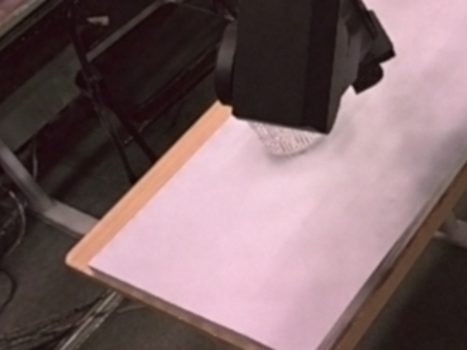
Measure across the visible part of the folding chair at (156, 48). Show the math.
True size: about 49.1 cm
Edge pixels: (80, 91), (233, 7)
Size in pixels = sqrt((233 - 80)^2 + (91 - 7)^2) = 175 px
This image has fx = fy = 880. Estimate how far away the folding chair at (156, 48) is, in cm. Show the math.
Depth = focal length * true size / size in pixels = 880 * 49.1 / 175 = 246.9 cm
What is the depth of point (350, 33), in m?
0.862
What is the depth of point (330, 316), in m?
1.113
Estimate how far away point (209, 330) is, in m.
1.224
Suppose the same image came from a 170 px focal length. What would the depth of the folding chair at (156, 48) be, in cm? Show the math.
Depth = focal length * true size / size in pixels = 170 * 49.1 / 175 = 47.7 cm
